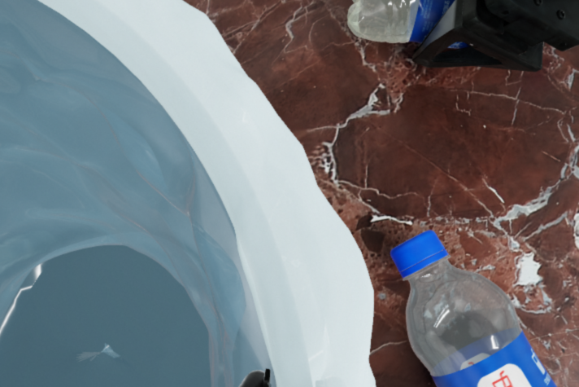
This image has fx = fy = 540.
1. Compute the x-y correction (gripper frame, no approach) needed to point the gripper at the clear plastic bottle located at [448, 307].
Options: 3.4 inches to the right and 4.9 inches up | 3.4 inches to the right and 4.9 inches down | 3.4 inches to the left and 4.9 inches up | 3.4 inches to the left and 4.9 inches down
3.4 inches to the right and 4.9 inches down
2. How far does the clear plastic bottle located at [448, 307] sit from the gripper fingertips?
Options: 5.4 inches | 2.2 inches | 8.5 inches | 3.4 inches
8.5 inches
